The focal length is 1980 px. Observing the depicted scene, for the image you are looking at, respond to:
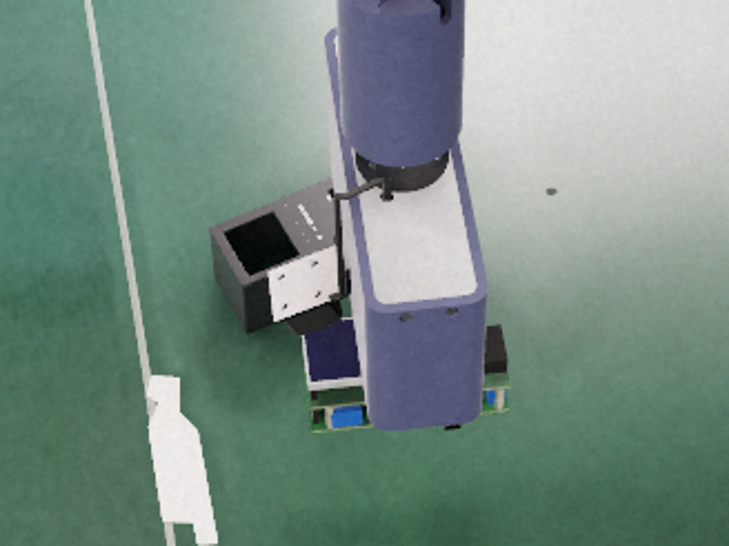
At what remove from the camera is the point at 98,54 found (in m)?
1.10

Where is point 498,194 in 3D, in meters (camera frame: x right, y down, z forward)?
(0.070, -0.041, 1.043)

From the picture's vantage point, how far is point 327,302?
0.83m

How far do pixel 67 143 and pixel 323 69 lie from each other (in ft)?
0.48

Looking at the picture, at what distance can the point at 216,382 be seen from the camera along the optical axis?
977 millimetres

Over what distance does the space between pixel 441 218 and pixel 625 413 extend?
0.24m

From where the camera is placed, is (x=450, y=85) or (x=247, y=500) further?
(x=247, y=500)

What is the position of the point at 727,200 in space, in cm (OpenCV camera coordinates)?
(18.7, -3.7, 104.0)

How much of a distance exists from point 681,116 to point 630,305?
0.13m

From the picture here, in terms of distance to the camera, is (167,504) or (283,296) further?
(167,504)

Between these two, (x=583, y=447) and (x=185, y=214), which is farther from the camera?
(x=185, y=214)

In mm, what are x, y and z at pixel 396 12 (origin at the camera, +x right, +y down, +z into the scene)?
(11, -91, 691)

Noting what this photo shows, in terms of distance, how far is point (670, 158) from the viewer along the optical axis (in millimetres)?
1056

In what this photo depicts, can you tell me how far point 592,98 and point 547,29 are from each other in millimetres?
54

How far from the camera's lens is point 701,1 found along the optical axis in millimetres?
1119

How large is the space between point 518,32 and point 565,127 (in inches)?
2.81

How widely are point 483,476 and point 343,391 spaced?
3.75 inches

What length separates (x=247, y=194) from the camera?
104.3 cm

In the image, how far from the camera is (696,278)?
1.01m

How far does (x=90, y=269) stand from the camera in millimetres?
1015

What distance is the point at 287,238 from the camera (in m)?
1.01

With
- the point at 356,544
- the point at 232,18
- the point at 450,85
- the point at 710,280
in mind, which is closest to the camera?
the point at 450,85

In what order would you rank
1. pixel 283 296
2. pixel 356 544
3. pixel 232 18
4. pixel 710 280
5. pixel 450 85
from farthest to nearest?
1. pixel 232 18
2. pixel 710 280
3. pixel 356 544
4. pixel 283 296
5. pixel 450 85
